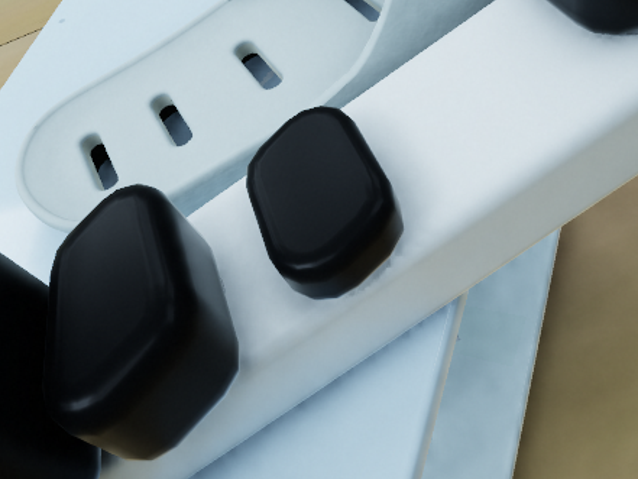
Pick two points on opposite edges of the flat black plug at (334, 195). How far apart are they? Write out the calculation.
True size ≈ 3.0 cm
Edge pixels: (262, 238), (381, 169)
Apparent size = √((381 − 262)² + (238 − 169)²) = 138 px
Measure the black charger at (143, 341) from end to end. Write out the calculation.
True size ≈ 5.7 cm
Edge pixels: (135, 460), (154, 186)
Apparent size = √((154 − 135)² + (460 − 186)²) = 275 px
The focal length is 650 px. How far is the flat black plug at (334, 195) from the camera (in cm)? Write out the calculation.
Distance from the camera = focal length × true size / apparent size = 650 × 3.0 / 138 = 14.1 cm
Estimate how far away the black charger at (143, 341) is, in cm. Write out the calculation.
Distance from the camera = focal length × true size / apparent size = 650 × 5.7 / 275 = 13.5 cm
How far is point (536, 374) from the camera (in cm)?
29.4
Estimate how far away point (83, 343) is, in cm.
12.8
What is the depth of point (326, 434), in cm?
16.4
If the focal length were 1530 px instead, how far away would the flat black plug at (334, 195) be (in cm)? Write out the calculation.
Distance from the camera = focal length × true size / apparent size = 1530 × 3.0 / 138 = 33.3 cm
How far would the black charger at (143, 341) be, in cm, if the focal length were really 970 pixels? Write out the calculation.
Distance from the camera = focal length × true size / apparent size = 970 × 5.7 / 275 = 20.1 cm
